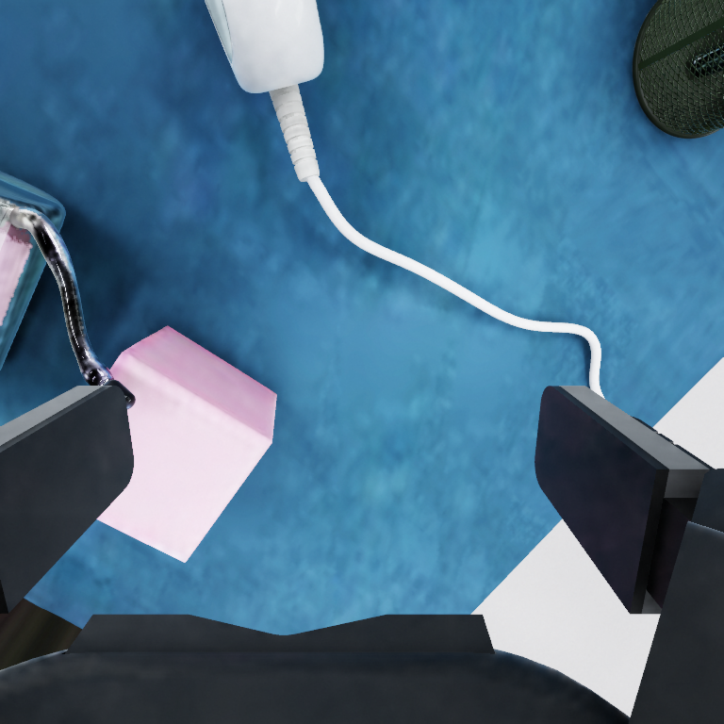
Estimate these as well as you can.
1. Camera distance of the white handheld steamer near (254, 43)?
Approx. 15.3 centimeters.
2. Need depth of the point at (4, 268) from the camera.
Approx. 18.4 centimeters.
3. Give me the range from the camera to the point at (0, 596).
Approx. 6.3 centimeters.
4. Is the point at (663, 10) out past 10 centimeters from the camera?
Yes.
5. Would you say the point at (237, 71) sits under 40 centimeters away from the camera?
Yes.
